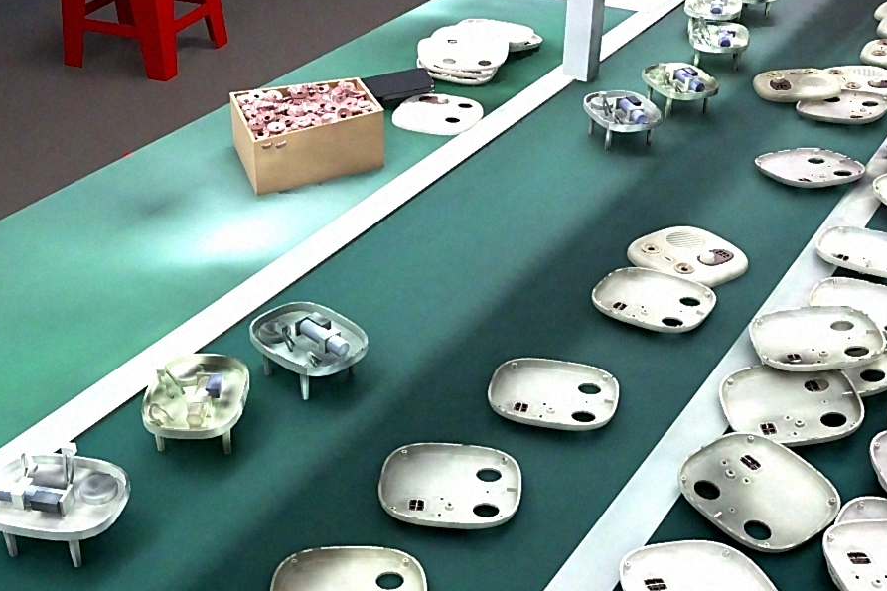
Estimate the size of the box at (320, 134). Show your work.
Actual span ≈ 18.3 cm
Endpoints: (234, 145), (384, 127)
Apparent span = √((384 − 234)² + (145 − 127)²) = 151 px
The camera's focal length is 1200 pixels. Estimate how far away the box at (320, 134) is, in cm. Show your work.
Depth = focal length × actual span / apparent span = 1200 × 18.3 / 151 = 145.4 cm
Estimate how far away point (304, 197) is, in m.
1.331
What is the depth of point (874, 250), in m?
1.213
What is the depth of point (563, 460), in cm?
95.4
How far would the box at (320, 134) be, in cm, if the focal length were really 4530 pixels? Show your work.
Depth = focal length × actual span / apparent span = 4530 × 18.3 / 151 = 549.0 cm
